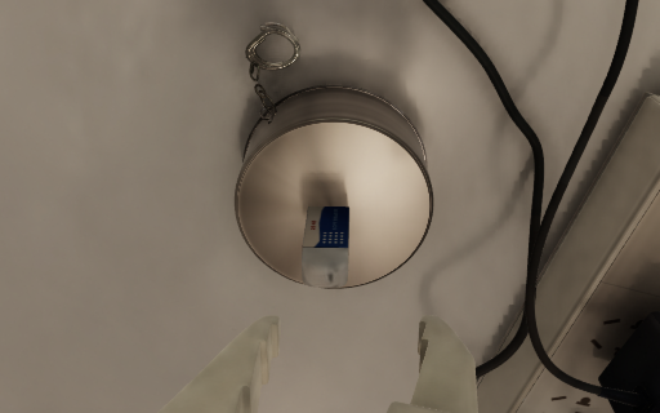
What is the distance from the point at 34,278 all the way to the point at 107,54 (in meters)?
0.125

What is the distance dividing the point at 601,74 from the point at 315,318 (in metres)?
0.170

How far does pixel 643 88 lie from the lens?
0.229 meters

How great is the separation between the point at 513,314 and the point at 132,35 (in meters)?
0.216

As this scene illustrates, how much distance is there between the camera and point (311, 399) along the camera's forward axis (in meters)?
0.323

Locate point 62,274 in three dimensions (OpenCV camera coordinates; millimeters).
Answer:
(-131, 33, 284)

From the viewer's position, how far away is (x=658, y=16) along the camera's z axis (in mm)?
215

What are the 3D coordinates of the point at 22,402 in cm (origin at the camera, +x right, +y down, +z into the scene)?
(-17.5, 11.1, 33.1)

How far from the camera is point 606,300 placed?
0.234 metres

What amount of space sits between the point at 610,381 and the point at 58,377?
27.7 centimetres

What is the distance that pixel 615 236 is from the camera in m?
0.224

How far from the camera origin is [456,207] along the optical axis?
258 mm

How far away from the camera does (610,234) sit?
8.95 inches

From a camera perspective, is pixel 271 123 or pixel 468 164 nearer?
pixel 271 123

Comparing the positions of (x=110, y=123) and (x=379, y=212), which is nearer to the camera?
(x=379, y=212)

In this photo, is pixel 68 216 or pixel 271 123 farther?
pixel 68 216

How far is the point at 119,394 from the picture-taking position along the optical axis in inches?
12.81
